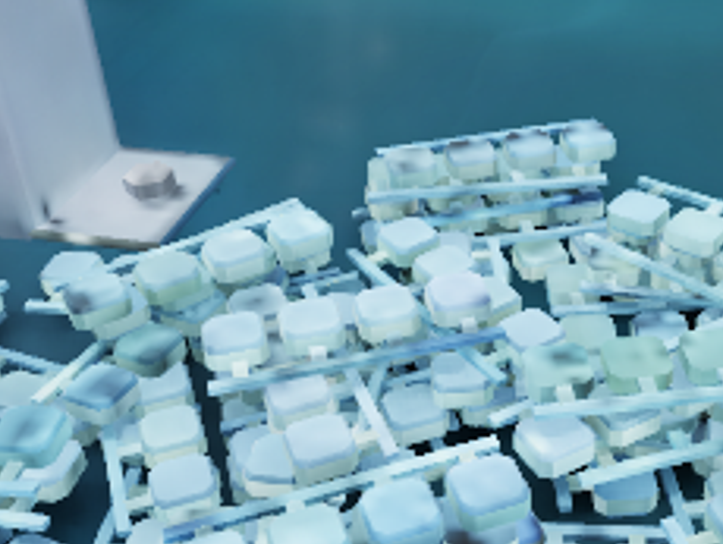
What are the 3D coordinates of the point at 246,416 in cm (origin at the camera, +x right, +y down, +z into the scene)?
(-2.0, 2.6, 20.5)

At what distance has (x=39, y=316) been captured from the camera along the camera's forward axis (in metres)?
0.247

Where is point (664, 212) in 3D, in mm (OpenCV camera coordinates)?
(62, -12, 228)

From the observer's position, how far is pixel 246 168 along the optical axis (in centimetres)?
29.3

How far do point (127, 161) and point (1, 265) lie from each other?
0.147 feet

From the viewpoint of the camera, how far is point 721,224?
0.222 metres

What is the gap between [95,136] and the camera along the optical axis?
0.289 m

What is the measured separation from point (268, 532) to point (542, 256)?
10.4 cm

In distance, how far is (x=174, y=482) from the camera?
7.44 inches

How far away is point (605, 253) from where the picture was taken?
0.233 metres

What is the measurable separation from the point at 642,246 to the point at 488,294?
5.7 cm

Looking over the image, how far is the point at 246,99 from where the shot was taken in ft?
1.071

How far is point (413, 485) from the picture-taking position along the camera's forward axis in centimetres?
16.4

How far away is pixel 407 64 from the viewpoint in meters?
0.338

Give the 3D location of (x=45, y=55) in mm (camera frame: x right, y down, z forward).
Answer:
(-70, -48, 266)
